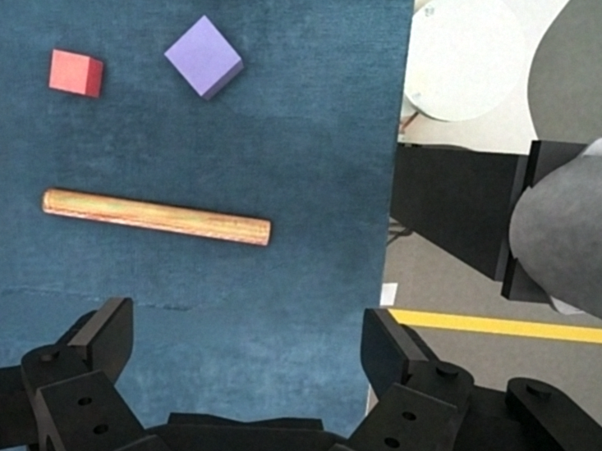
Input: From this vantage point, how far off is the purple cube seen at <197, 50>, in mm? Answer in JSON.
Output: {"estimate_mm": 360}
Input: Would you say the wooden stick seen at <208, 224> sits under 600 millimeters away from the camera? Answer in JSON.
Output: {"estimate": true}
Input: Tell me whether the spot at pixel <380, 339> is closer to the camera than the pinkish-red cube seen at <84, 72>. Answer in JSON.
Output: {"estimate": true}
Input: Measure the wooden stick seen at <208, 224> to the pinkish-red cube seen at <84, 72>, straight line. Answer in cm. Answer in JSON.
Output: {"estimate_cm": 18.9}
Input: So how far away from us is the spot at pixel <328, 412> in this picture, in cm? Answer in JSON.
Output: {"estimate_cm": 50.6}
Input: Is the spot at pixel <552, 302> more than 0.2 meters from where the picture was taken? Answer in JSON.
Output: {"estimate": true}
